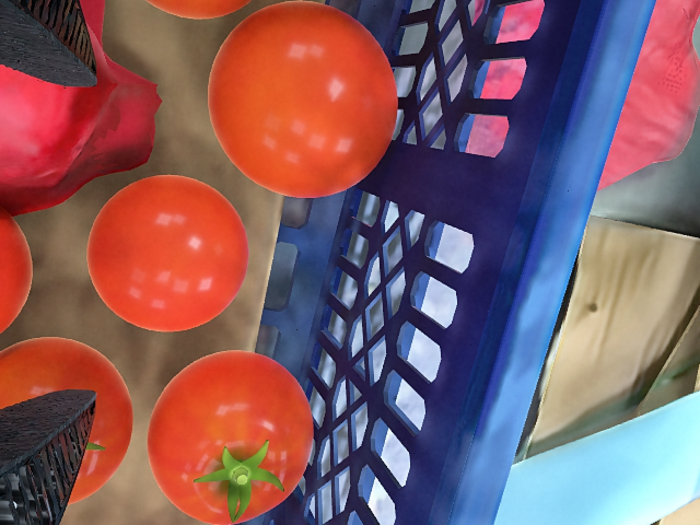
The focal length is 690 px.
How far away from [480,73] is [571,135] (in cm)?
6.4

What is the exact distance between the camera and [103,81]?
232mm

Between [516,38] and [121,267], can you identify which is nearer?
[121,267]

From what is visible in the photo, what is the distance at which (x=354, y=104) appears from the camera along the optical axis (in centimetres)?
23.6

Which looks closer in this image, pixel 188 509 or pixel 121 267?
pixel 121 267

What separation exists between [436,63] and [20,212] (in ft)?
0.530

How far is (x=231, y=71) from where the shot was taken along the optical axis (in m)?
0.235

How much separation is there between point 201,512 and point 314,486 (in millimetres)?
48

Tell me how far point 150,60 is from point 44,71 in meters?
0.107

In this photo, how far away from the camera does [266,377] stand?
0.265 metres

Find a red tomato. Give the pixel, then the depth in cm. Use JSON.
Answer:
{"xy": [176, 230], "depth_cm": 23.8}

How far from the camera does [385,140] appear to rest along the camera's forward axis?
0.254 meters

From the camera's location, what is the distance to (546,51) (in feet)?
0.616

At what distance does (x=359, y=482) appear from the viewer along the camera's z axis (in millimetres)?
244

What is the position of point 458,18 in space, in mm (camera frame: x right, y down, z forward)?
(39, -87, 244)

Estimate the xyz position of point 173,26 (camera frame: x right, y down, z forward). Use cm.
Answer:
(-7.0, -9.3, 27.3)

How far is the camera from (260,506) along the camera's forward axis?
263 millimetres

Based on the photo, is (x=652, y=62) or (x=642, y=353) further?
(x=642, y=353)

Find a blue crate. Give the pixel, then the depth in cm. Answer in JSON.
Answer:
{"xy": [559, 106], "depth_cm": 17.5}
